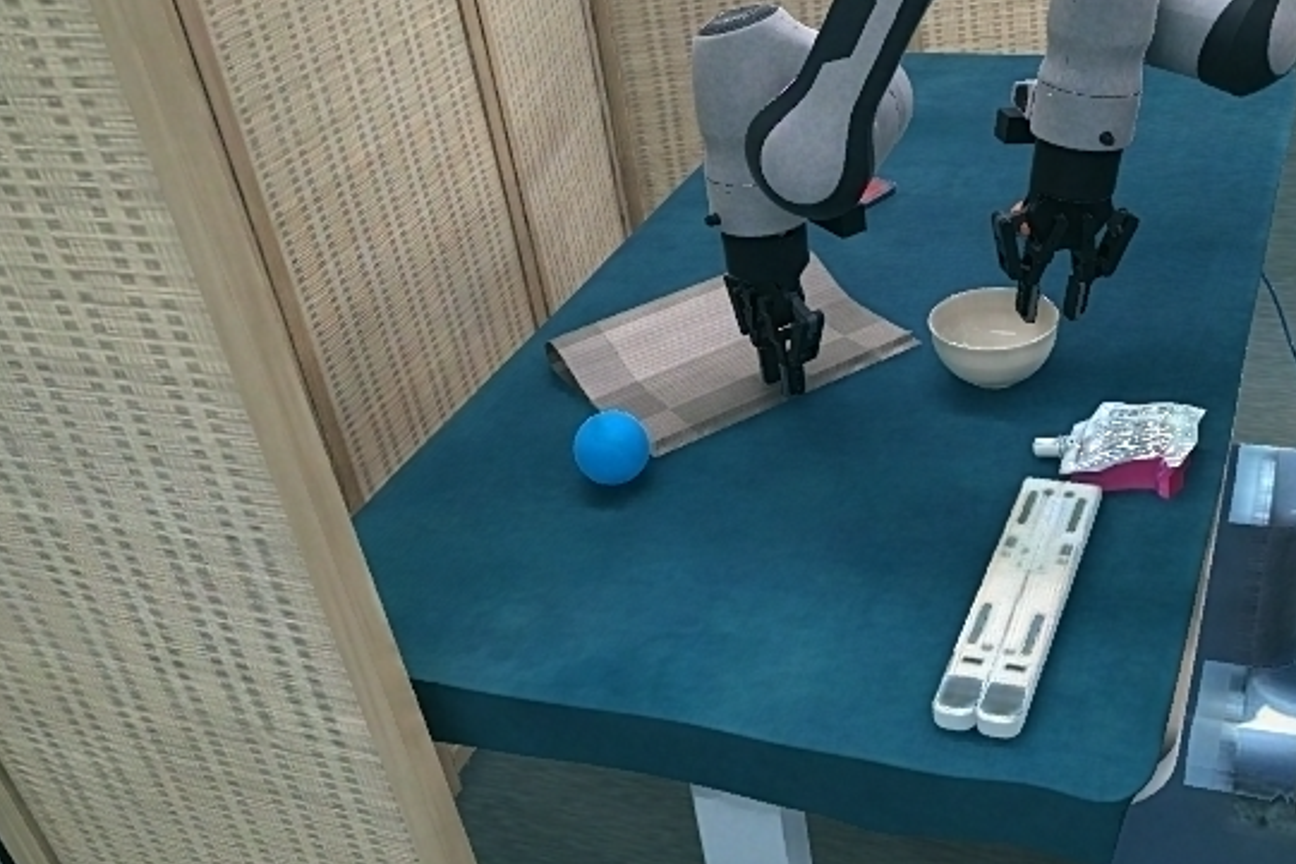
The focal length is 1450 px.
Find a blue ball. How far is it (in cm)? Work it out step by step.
Pixel: (597, 455)
Edges: (612, 411), (612, 485)
Size in pixels = 485 − 411 = 74 px
Real size ≈ 6.3 cm
Depth = focal length × real size / size in pixels = 1450 × 6.3 / 74 = 123.4 cm
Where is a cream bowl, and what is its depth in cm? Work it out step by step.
Pixel: (1004, 350)
Edges: (931, 337), (1055, 337)
Size in pixels = 1055 − 931 = 124 px
Real size ≈ 10.9 cm
Depth = focal length × real size / size in pixels = 1450 × 10.9 / 124 = 127.5 cm
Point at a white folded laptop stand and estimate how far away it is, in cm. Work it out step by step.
Pixel: (1007, 611)
Edges: (977, 591), (1058, 619)
Size in pixels = √((1058 − 977)² + (619 − 591)²) = 86 px
Real size ≈ 6.4 cm
Depth = focal length × real size / size in pixels = 1450 × 6.4 / 86 = 107.9 cm
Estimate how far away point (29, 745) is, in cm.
121.7
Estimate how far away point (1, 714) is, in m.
1.20
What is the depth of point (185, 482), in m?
0.96
